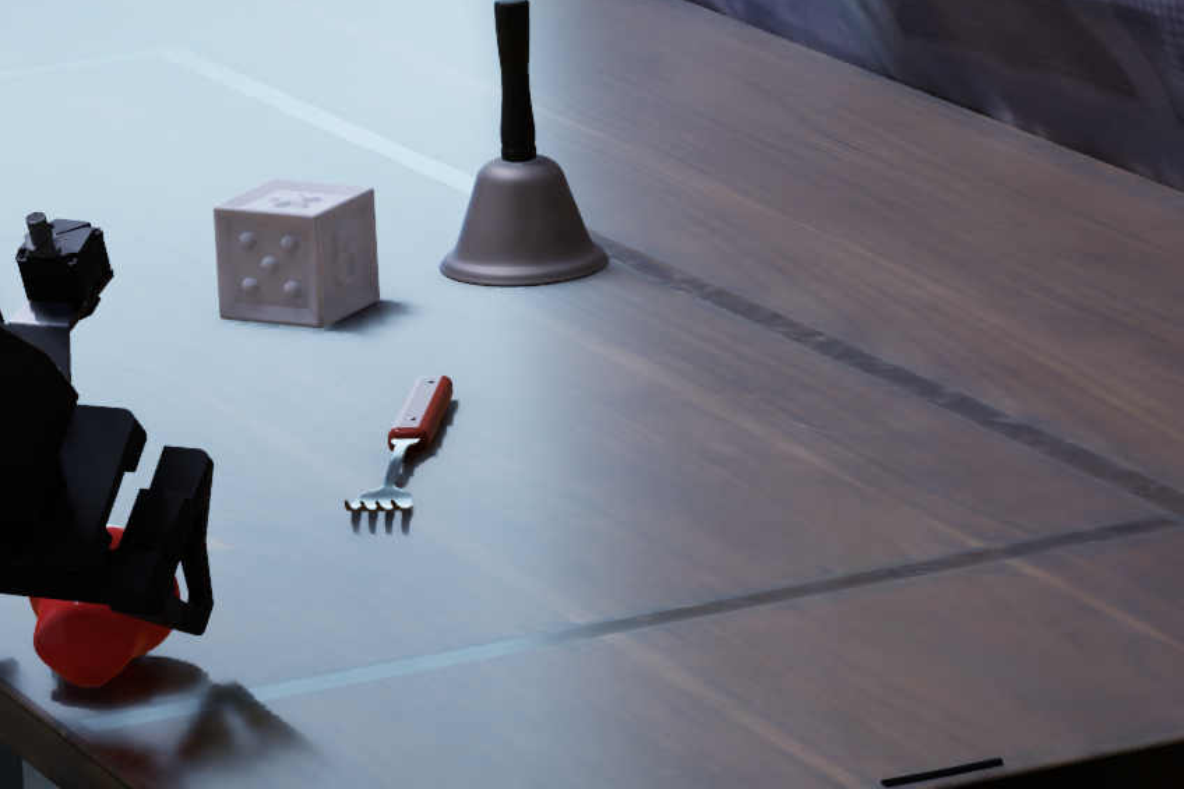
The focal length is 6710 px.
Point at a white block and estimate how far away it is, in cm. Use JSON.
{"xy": [306, 229], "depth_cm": 298.0}
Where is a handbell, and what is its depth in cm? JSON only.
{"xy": [520, 218], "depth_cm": 304.5}
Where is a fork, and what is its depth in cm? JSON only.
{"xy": [418, 425], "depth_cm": 278.7}
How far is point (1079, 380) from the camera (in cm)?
283.7
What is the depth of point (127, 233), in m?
3.176
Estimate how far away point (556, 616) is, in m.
2.559
